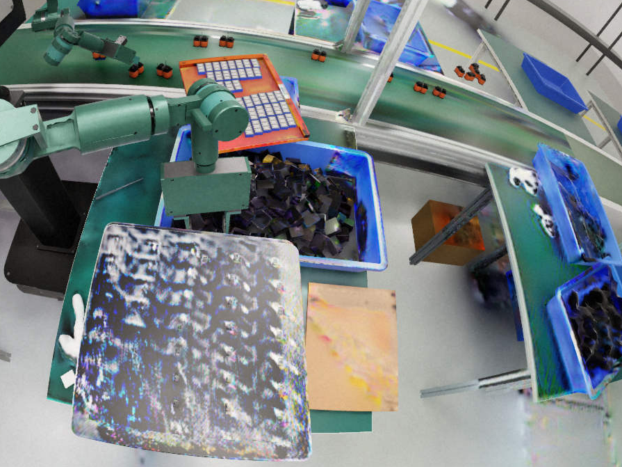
> Of the two, the orange board at (x=354, y=381) and the point at (x=365, y=289), which one is farther back?
The point at (x=365, y=289) is farther.
> Tell me whether the plastic tray at (x=124, y=320) is closer to the camera than the orange tray at (x=281, y=136). Reply YES or NO.
YES
> Guess how far the point at (x=142, y=223) is from the lens.
Close to 79.6 centimeters.
